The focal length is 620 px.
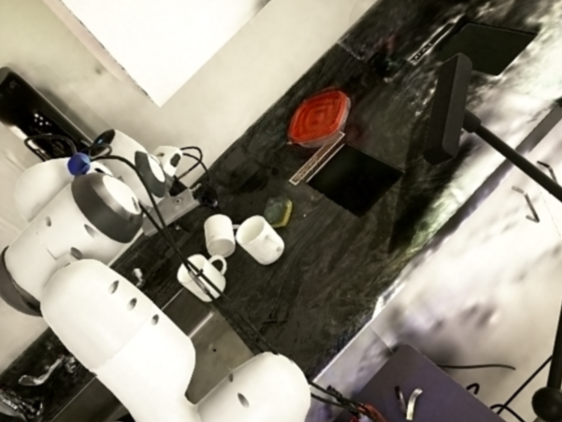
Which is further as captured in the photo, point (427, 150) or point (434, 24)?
point (434, 24)

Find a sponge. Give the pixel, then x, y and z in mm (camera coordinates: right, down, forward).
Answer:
(280, 205), at (-2, -13, 1482)

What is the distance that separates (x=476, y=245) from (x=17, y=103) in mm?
971

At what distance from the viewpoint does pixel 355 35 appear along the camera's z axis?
1649mm

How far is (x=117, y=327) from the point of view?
2.347 ft

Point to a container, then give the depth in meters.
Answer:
[336, 137], 1.533 meters

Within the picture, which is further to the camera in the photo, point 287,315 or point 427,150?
point 287,315

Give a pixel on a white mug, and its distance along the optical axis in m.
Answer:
(218, 239), 1.456 m

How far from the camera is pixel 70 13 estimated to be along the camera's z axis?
3.358ft

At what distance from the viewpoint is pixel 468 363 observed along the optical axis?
4.754ft

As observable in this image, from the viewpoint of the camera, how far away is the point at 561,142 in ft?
4.288

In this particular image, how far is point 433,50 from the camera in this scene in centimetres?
156.3

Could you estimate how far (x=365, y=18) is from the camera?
5.392 ft

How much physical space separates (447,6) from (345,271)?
838 millimetres

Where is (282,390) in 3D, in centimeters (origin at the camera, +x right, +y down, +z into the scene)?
(0.2, 22.2, 76.6)

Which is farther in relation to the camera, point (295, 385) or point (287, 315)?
point (287, 315)

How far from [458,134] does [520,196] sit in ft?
1.862

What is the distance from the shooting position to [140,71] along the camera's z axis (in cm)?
108.2

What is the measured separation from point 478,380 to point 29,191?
3.735 ft

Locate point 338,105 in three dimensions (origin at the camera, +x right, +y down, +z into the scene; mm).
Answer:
(143, -266, 1553)
